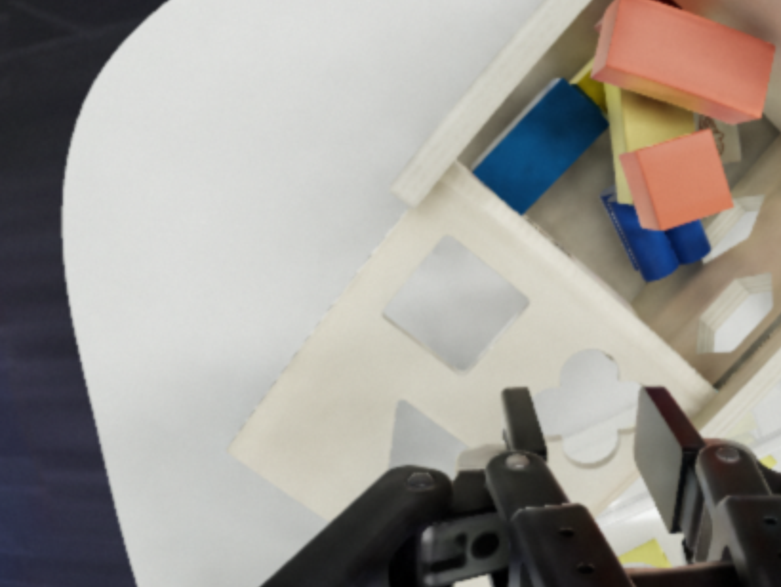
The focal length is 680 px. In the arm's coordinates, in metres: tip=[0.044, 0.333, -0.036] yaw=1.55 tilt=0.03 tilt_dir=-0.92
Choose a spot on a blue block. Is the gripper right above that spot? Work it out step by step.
Blue block: at (541, 153)
Going straight down, the gripper lands at: (555, 346)
Error right in the picture: about 0.004 m
Error up in the picture: about 0.056 m
Picture right, in the arm's axes = (cos(yaw), sin(yaw)) = (cos(1.55), sin(1.55)) = (0.021, 1.000)
Picture up, in the arm's axes = (-sin(yaw), cos(yaw)) = (-1.000, 0.021)
Move = error right * picture right + error up * picture up = 0.004 * (0.021, 1.000) + 0.056 * (-1.000, 0.021) = (-0.056, 0.005) m
Goal = tip + move = (0.044, 0.333) + (-0.056, 0.005) = (-0.012, 0.338) m
Distance to move = sqrt((-0.056)^2 + 0.005^2) = 0.056 m
Lined up (within 0.02 m)? 0.056 >= 0.02, so no
